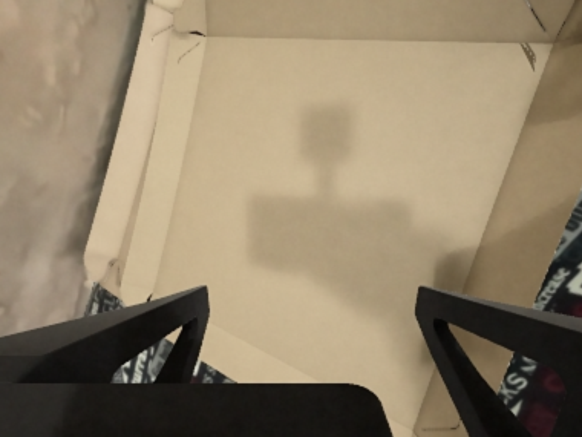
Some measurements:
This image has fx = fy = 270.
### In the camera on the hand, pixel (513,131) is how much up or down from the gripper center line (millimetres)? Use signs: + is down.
-72

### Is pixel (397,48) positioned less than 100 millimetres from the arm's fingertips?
no

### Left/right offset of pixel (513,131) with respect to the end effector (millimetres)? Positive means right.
160

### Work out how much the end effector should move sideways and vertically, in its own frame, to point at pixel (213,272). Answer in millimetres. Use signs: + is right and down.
-100, 84

